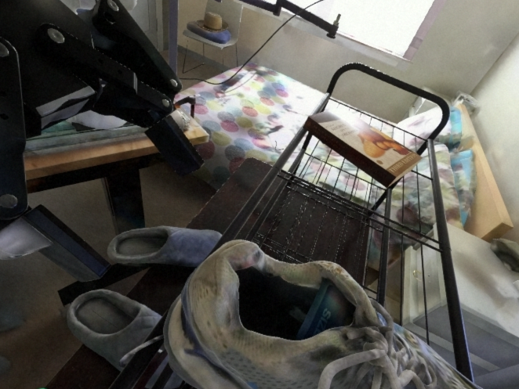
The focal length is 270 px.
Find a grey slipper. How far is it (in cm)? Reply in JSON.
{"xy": [160, 250], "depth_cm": 55.2}
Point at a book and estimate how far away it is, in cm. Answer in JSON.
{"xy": [372, 151], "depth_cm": 48.6}
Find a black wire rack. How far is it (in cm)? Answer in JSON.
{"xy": [449, 273], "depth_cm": 36.4}
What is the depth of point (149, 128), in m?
0.173
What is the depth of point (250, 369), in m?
0.155
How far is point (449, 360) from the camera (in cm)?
108.0
